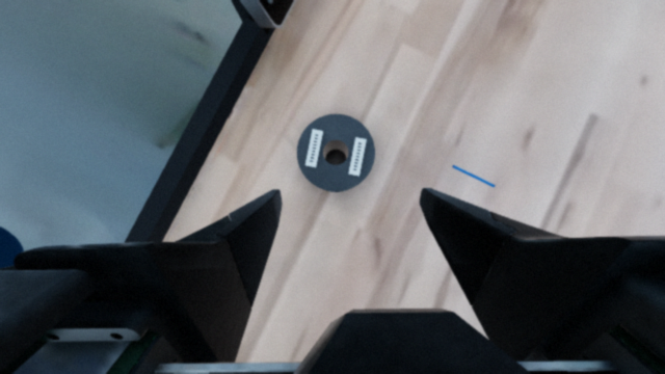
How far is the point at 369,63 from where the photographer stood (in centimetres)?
21.7

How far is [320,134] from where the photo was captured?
177mm

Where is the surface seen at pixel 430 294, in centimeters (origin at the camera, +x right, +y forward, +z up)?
(10.4, 20.6, -11.3)

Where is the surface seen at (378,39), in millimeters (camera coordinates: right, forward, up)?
(52, 218, 164)

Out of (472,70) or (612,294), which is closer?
(612,294)

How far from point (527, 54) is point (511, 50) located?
17mm

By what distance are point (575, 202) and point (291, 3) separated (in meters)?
0.353

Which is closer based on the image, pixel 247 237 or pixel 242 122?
pixel 247 237

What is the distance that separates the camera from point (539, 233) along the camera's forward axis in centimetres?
6.2

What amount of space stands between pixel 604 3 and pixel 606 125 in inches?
5.34

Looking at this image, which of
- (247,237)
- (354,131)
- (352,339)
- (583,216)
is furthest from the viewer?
(583,216)

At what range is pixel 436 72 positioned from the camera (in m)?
0.215

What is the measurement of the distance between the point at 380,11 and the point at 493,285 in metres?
0.276

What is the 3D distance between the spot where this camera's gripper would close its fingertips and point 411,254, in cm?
13.5

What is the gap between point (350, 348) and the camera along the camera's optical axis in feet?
0.079

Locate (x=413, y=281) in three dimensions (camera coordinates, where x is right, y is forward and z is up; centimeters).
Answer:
(8.5, 20.7, -10.0)

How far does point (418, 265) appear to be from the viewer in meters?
0.207

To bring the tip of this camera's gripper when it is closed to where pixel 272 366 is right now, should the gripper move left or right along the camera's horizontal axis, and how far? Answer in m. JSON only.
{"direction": "left", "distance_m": 0.024}

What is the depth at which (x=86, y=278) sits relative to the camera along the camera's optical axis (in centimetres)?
3.6

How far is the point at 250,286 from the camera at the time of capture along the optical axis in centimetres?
7.8

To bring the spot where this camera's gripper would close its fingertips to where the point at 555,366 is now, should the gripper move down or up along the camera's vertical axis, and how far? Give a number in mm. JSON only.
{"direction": "down", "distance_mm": 30}

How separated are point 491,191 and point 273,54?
11.12 inches

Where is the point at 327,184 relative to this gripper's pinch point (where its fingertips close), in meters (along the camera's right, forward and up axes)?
(-0.015, 0.061, 0.010)

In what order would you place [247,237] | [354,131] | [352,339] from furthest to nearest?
[354,131] > [247,237] > [352,339]

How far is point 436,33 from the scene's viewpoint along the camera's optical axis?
8.53 inches

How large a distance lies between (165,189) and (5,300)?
20.2cm

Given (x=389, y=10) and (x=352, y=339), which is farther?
(x=389, y=10)
